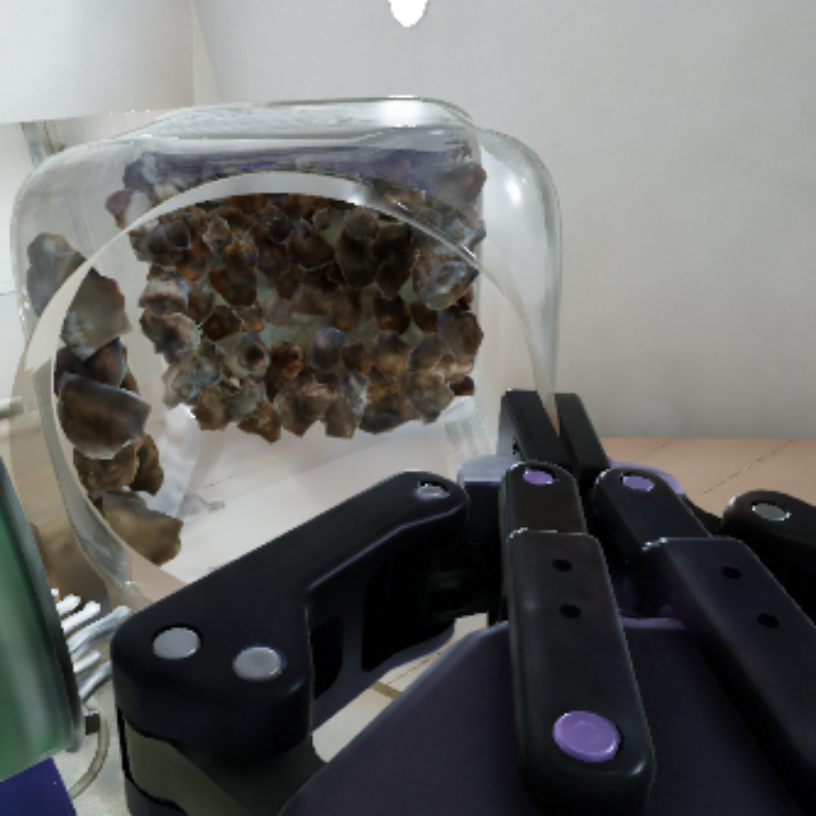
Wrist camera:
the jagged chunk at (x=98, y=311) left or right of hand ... Left
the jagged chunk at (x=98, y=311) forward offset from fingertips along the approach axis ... 0.7 centimetres
